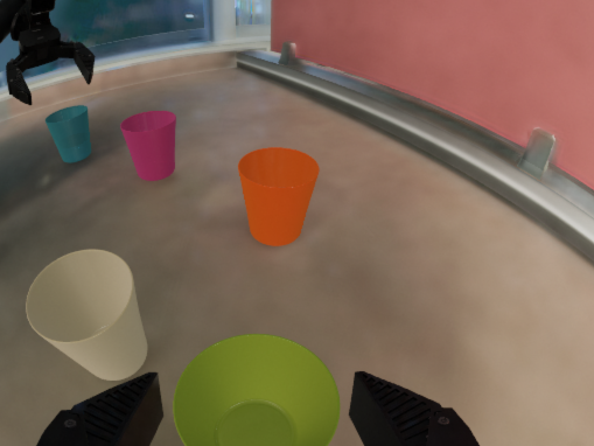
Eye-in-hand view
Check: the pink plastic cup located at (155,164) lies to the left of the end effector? Yes.
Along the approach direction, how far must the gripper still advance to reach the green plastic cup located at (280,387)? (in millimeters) 37 mm.
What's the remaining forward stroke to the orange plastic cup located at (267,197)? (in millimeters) 140 mm.
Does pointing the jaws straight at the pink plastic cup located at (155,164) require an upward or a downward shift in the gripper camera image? Up.
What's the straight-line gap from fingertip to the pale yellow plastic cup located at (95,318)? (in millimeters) 164 mm.
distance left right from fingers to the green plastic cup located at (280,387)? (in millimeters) Right by 17 mm.
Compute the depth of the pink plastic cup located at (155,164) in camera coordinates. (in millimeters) 422 mm.
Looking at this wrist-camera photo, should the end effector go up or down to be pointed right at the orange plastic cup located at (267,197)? Up.
